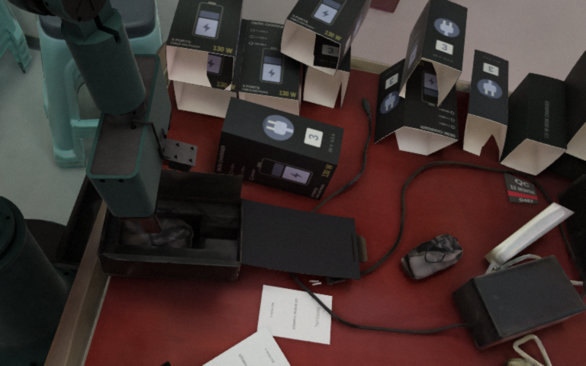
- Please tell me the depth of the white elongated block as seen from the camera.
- Looks like 79.9 cm.
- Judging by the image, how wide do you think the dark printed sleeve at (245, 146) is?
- About 12.4 cm.
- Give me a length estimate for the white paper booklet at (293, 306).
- Roughly 10.3 cm at its longest.
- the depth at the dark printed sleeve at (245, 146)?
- About 74.3 cm.
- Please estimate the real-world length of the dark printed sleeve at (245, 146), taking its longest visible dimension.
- 18.0 cm end to end.
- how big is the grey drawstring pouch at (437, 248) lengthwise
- 10.4 cm or so.
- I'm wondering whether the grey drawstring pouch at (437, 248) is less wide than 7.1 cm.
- Yes.
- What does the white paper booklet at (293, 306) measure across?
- Around 7.1 cm, I'd say.
